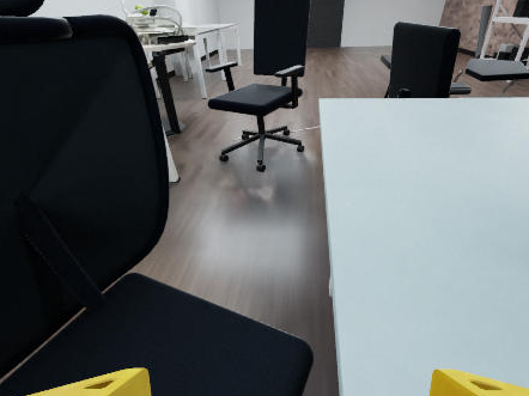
Prompt: Is point (503, 214) within a radius of 0.9 metres around the gripper fingertips?
1: No 2: Yes
Response: 2

Prompt: would 0.3 metres of forward travel leave the gripper short of point (402, 376)
1: No 2: Yes
Response: 1

Prompt: how far from point (414, 366) are the gripper tips right now
1: 0.174 metres 2: 0.080 metres
Response: 1

Prompt: Left of the end effector or right of it, where's point (402, 376)?
1: left 2: right
Response: 2

